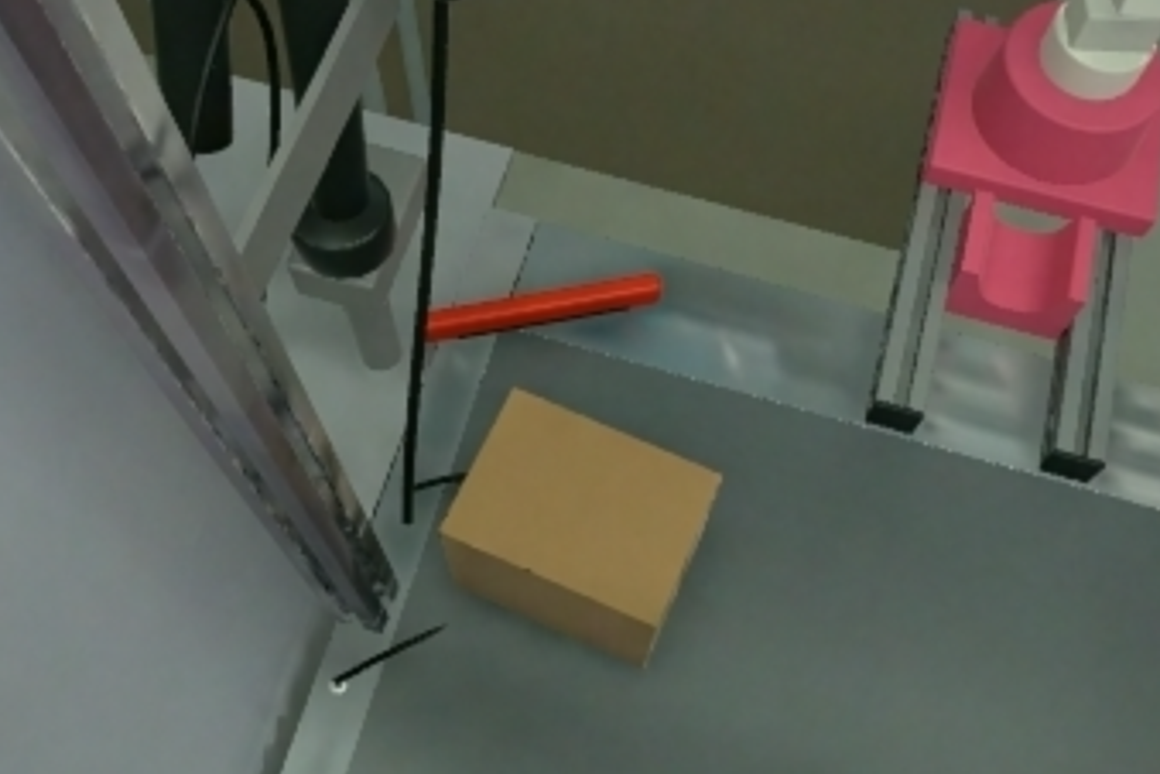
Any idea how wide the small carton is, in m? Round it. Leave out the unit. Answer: 0.12
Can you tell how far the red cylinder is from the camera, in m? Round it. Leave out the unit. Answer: 0.73
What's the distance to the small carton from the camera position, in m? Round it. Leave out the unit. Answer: 0.60
